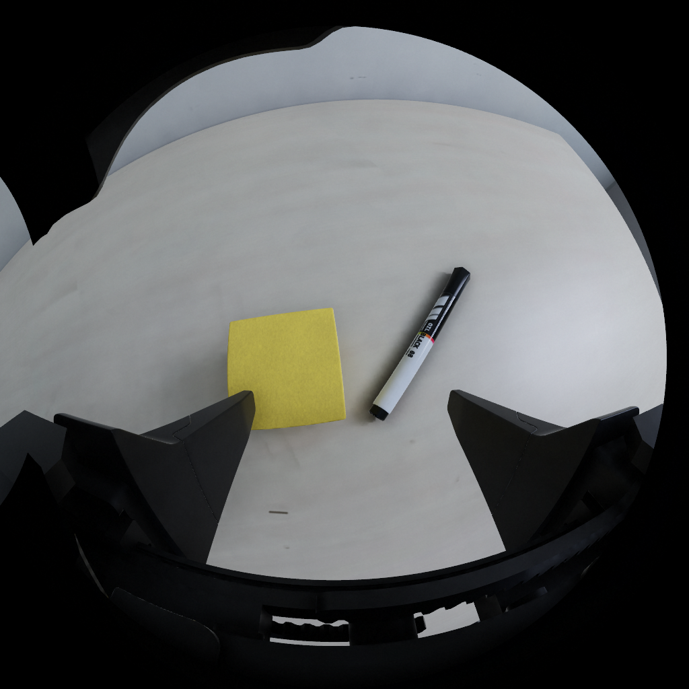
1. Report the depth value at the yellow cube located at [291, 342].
13.7 centimeters.
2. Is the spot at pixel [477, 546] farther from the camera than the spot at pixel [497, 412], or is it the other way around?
The spot at pixel [477, 546].
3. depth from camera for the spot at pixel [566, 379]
20.3 centimeters.
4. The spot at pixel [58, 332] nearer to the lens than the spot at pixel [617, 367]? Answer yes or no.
Yes.
